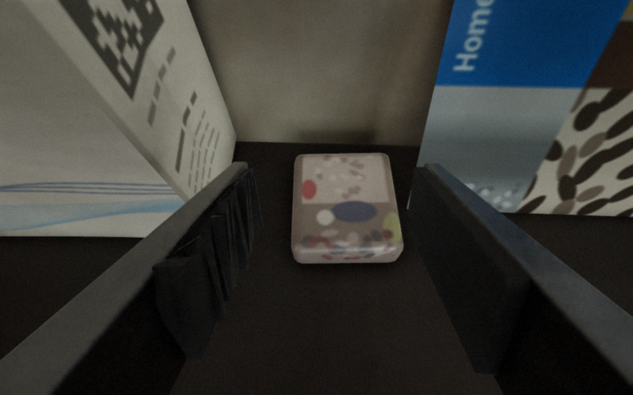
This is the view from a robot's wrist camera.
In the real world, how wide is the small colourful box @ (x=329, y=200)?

around 53 mm

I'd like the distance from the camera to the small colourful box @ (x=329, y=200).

around 150 mm

